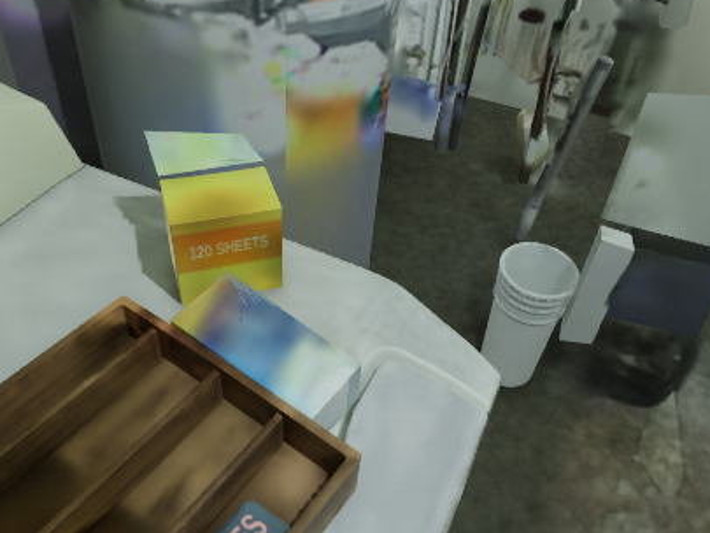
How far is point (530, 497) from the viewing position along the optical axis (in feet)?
5.260

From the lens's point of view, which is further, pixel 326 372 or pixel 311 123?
pixel 311 123

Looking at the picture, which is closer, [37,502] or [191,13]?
[37,502]

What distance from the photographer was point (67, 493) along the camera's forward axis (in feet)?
1.777

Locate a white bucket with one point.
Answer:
[523,269]

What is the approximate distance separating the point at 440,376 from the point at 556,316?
3.336 ft

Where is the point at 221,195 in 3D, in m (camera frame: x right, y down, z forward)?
(-0.127, -0.068, 0.666)

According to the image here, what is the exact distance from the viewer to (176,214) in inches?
25.22

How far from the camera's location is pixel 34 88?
1.424 metres

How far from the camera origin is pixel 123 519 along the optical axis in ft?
1.735

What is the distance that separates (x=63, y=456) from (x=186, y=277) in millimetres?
196

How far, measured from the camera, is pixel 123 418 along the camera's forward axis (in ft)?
1.943

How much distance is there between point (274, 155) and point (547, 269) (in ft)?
2.810

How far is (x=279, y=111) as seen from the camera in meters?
1.137

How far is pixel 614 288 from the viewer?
1.418 meters

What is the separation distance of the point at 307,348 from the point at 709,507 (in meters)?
1.447

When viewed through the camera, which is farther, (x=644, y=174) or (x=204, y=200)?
(x=644, y=174)

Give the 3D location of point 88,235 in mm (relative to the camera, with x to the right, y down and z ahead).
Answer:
(-291, -33, 770)
